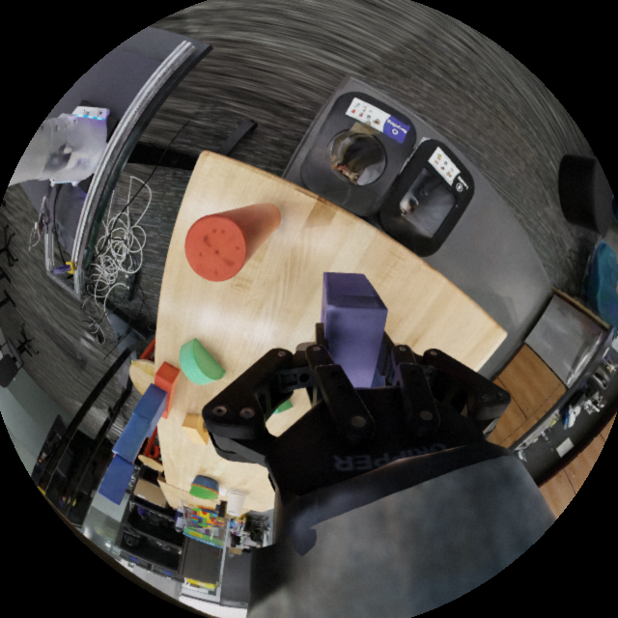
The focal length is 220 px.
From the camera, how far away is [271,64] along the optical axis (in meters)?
0.68

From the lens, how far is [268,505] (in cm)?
82.7

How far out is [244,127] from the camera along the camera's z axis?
820 mm

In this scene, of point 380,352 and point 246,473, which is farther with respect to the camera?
point 246,473

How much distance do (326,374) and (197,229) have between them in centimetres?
9.5

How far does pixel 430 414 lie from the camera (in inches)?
2.51

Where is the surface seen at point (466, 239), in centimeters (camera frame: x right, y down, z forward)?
(101.8, -44.5, 114.9)

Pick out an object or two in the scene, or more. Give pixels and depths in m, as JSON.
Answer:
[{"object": "recycling bin", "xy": [354, 124], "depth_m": 0.498}, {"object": "red cylinder block", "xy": [214, 255], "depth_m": 0.109}, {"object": "green half round block", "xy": [205, 372], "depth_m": 0.306}, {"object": "black bin", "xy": [440, 186], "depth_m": 0.756}, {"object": "blue block", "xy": [119, 470], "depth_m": 0.176}]

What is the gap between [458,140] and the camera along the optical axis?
0.86 meters

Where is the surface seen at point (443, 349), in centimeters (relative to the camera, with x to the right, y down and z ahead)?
(23.1, 6.9, 33.3)

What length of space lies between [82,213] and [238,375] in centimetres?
49.7

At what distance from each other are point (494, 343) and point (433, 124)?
1275mm

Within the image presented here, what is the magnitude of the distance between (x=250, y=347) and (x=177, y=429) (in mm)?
395

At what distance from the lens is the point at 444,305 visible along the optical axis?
29.5 centimetres

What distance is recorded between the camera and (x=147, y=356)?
2.649 ft

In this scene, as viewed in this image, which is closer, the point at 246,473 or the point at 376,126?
the point at 376,126

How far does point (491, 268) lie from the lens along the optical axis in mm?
1236

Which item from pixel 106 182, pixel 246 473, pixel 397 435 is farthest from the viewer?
pixel 246 473
